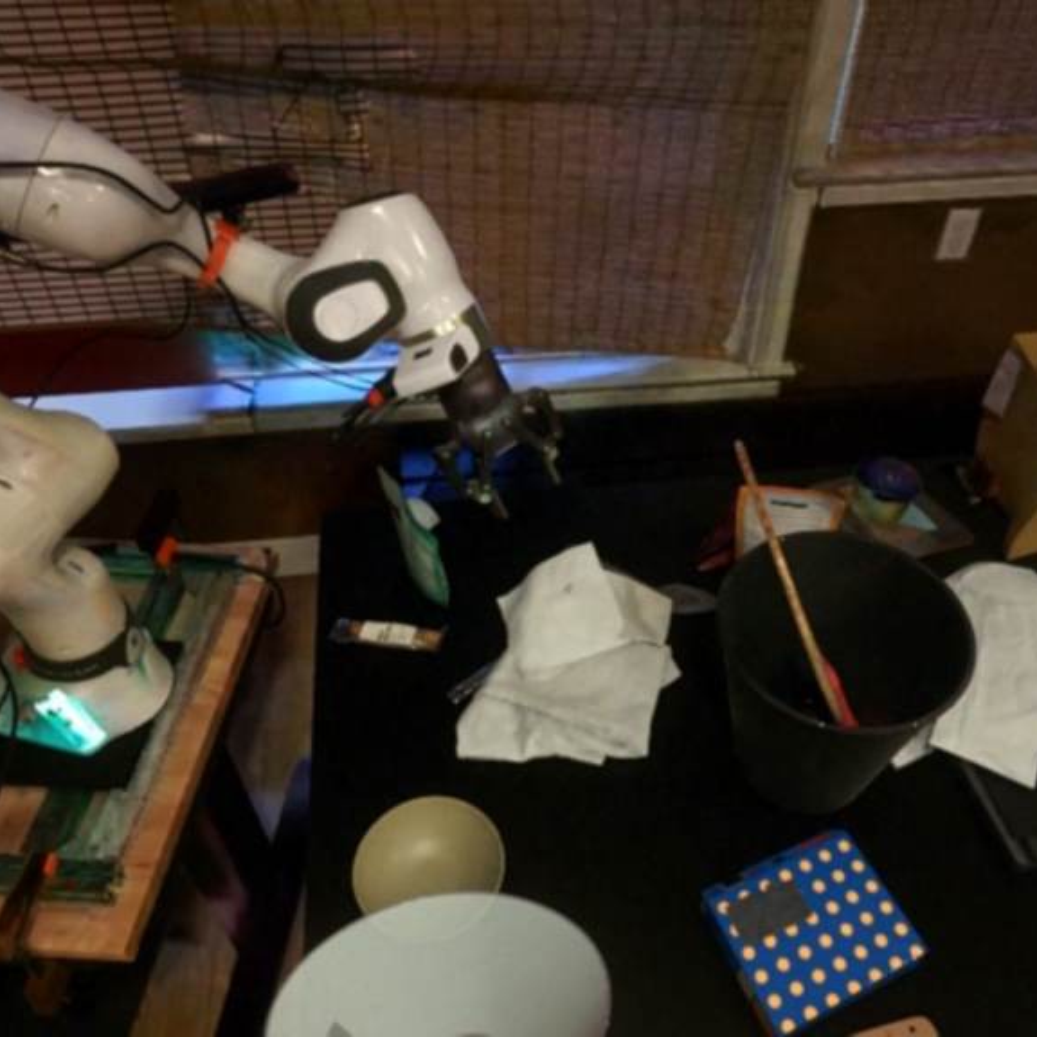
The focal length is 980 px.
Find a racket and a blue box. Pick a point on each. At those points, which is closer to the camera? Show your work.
Racket: pixel (839, 697), depth: about 117.7 cm
Blue box: pixel (794, 940), depth: about 105.7 cm
Compare the depths: 105.7 < 117.7
Closer: blue box
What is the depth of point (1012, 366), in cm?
144.8
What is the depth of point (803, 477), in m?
1.624
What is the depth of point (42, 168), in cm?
78.7
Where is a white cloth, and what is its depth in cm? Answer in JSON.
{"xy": [557, 721], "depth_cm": 125.4}
